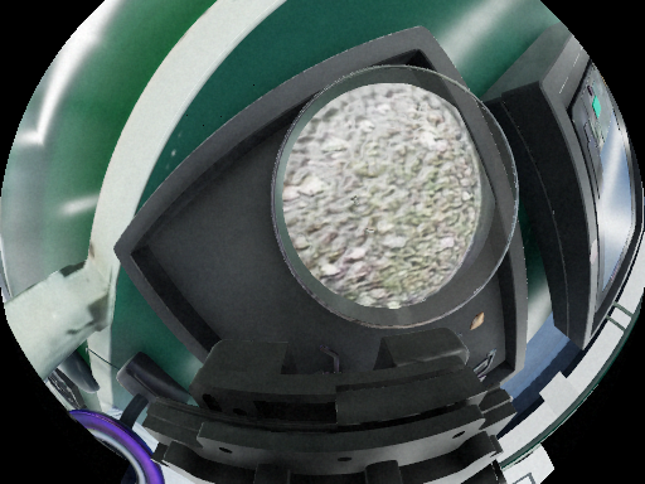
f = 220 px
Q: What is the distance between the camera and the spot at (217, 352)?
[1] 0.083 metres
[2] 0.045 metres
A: 2
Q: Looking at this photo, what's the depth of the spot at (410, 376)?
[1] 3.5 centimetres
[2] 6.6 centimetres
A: 1
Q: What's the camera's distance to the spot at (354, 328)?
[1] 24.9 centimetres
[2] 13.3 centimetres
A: 2
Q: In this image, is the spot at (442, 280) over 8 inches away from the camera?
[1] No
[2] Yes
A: 1
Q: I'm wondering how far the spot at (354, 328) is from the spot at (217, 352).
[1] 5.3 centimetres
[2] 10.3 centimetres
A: 2
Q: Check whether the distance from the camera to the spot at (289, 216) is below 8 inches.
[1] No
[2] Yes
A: 2
